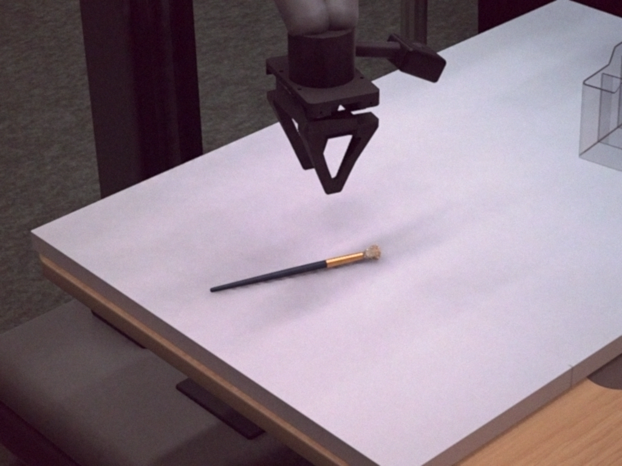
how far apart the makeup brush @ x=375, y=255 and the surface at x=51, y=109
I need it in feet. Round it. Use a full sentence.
The segment joining the makeup brush @ x=375, y=255 and the surface at x=51, y=109 has a length of 6ft.
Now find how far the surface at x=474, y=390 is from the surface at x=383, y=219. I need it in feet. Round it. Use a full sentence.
Going straight from the surface at x=383, y=219 to the surface at x=474, y=390 covers 1ft.
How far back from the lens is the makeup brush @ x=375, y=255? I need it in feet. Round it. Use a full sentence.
The scene depth at the makeup brush @ x=375, y=255 is 4ft.
